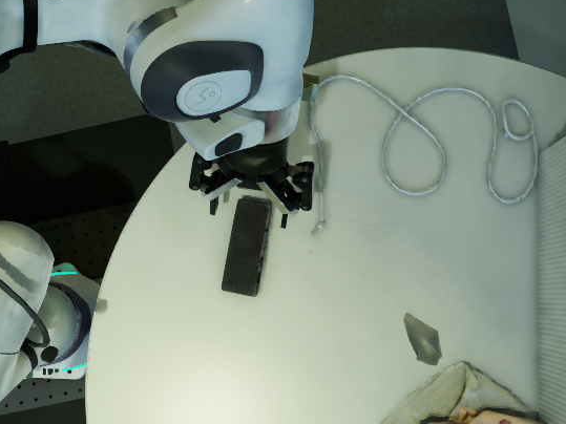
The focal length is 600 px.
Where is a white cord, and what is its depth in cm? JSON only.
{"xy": [531, 183], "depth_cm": 81.1}
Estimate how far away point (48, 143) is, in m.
1.10
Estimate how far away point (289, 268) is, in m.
0.82
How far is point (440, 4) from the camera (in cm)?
203.4
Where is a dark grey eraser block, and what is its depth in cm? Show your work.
Pixel: (239, 261)
Endpoints: (238, 293), (254, 200)
Apparent span = √((254 - 238)² + (293 - 200)²) = 94 px
Real span ≈ 12.6 cm
Depth = focal length × real span / apparent span = 600 × 12.6 / 94 = 80.4 cm
